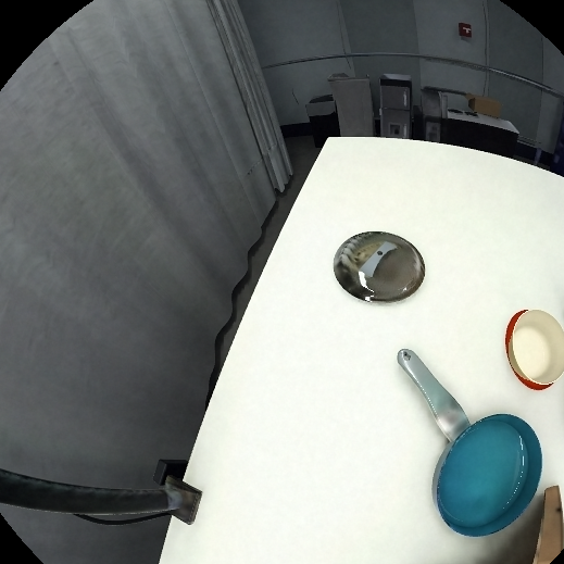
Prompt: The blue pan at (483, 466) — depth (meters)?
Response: 0.129

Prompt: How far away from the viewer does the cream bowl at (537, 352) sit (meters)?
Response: 0.162

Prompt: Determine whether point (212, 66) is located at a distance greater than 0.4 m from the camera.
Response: Yes

